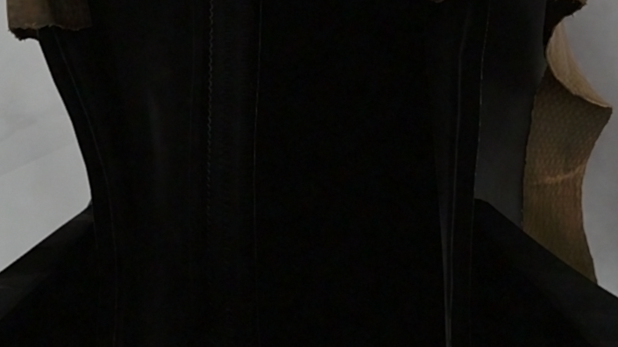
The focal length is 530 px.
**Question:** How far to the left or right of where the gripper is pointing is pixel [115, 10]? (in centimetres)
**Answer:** Left: 3.4 cm

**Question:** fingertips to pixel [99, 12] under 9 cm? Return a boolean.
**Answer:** True

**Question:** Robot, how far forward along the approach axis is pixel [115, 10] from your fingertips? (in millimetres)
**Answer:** 6 mm

